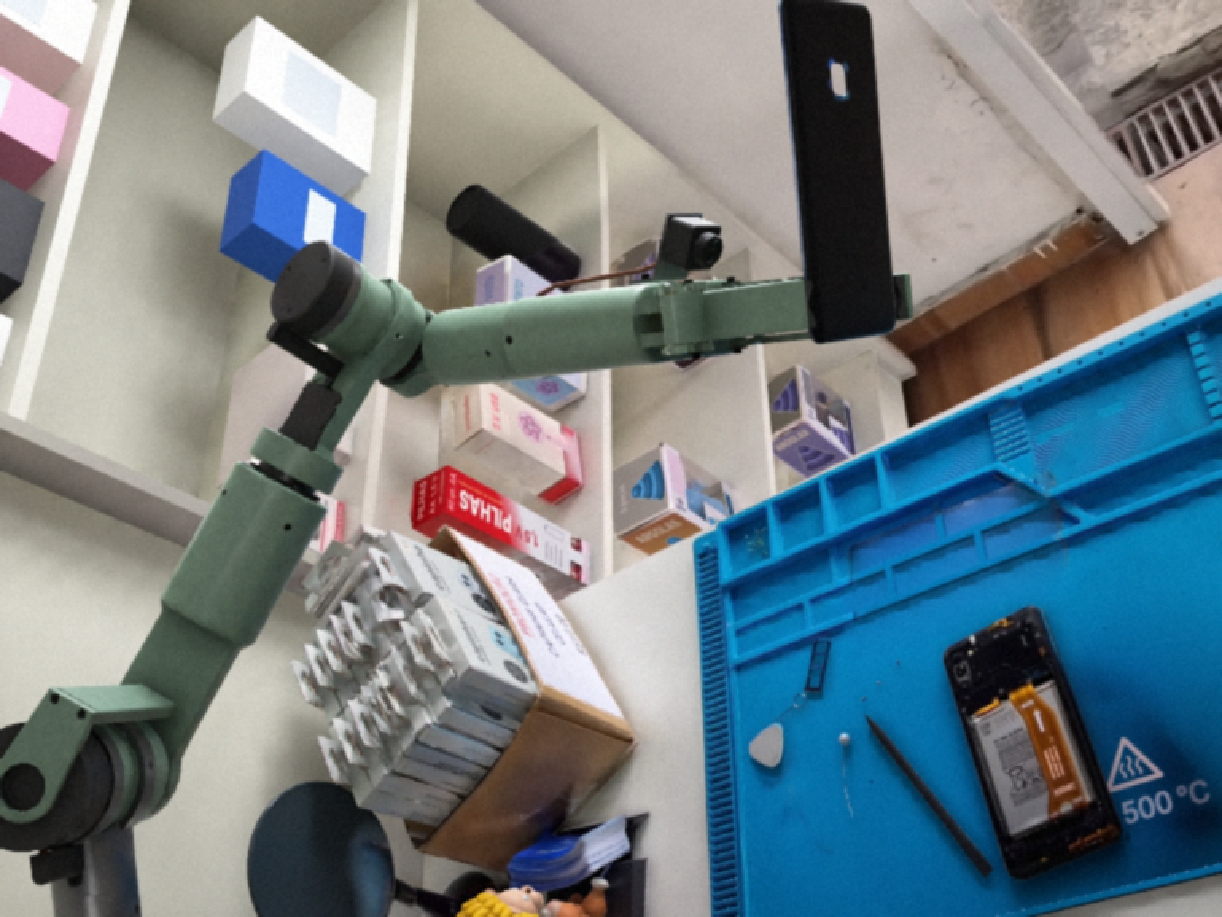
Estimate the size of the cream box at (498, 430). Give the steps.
Physical size ≈ 17.7 cm
Endpoints: (452, 404), (582, 478)
Size in the image = sqrt((582 - 452)^2 + (478 - 404)^2) = 150 px
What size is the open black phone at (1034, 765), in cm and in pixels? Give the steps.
Physical size ≈ 16.1 cm
Endpoints: (984, 627), (1070, 862)
Size in the image = sqrt((1070 - 984)^2 + (862 - 627)^2) = 250 px
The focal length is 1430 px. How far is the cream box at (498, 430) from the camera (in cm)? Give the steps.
Distance from the camera = focal length * physical size / size in the image = 1430 * 17.7 / 150 = 168.7 cm
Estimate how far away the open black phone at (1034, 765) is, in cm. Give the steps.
Distance from the camera = focal length * physical size / size in the image = 1430 * 16.1 / 250 = 92.1 cm
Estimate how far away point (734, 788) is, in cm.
103.7
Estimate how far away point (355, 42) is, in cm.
181.5
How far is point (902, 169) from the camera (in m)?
2.173
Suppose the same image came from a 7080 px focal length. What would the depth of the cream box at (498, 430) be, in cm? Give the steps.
Distance from the camera = focal length * physical size / size in the image = 7080 * 17.7 / 150 = 835.4 cm
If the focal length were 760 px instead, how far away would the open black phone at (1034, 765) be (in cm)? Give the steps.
Distance from the camera = focal length * physical size / size in the image = 760 * 16.1 / 250 = 48.9 cm
